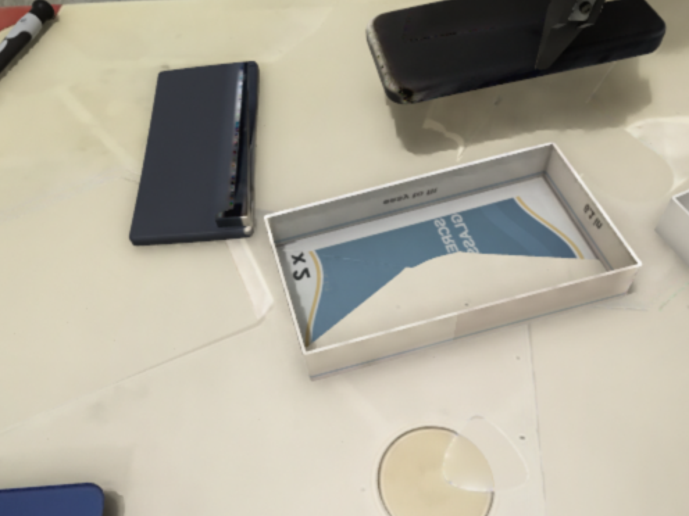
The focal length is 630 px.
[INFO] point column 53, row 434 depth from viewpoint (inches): 11.9
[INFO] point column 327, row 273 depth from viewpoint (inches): 13.7
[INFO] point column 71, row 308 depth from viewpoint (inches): 13.6
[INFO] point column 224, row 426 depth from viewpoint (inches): 11.8
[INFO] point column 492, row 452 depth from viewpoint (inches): 11.2
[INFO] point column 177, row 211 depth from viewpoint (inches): 14.6
